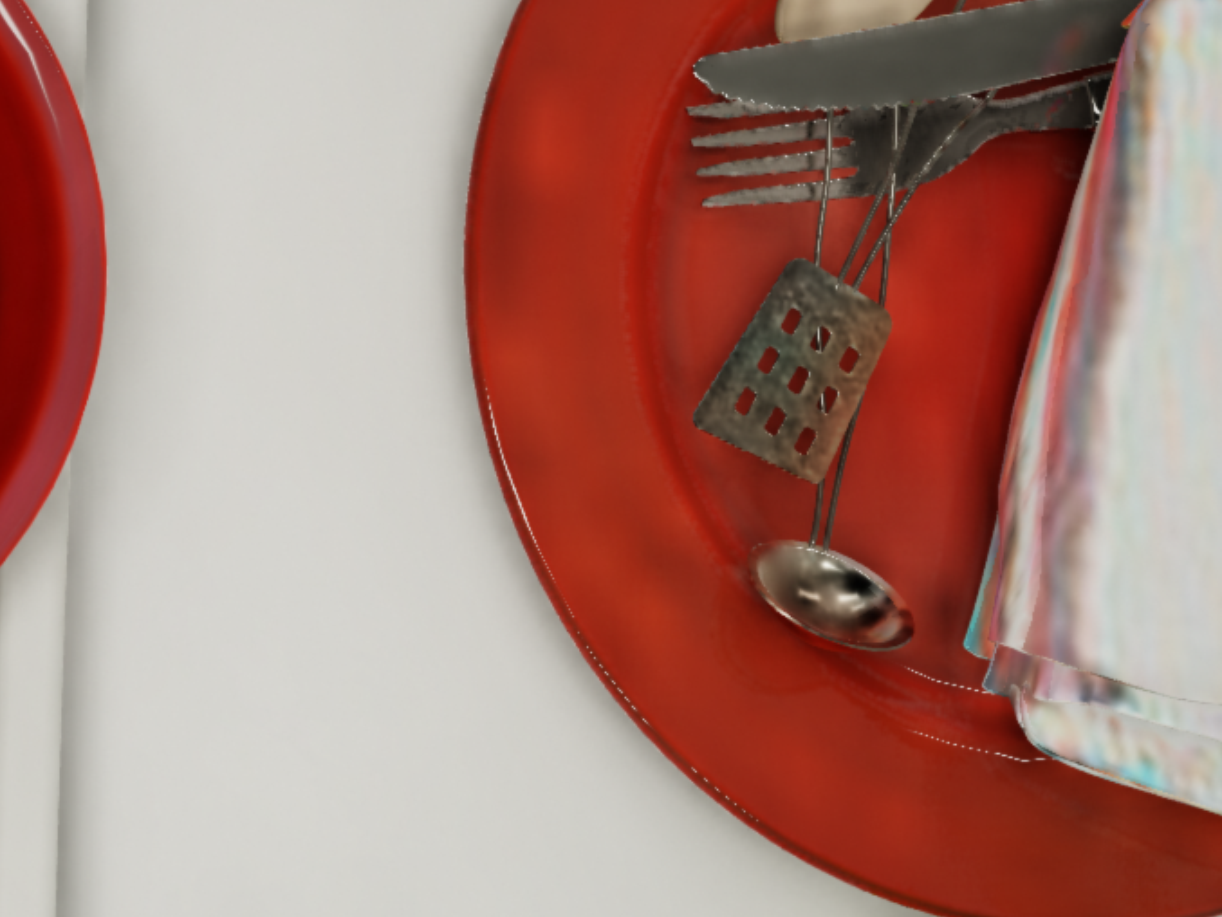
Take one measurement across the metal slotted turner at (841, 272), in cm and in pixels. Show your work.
Actual span: about 7.7 cm
Edge pixels: (753, 456), (909, 132)
Apparent span = sqrt((909 - 753)^2 + (456 - 132)^2) = 360 px
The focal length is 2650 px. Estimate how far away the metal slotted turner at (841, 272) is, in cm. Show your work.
Distance from the camera = focal length * actual span / apparent span = 2650 * 7.7 / 360 = 56.7 cm
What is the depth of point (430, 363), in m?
0.54
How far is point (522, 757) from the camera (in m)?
0.53
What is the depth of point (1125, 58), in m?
0.54
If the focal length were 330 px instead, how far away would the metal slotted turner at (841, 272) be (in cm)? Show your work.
Distance from the camera = focal length * actual span / apparent span = 330 * 7.7 / 360 = 7.1 cm
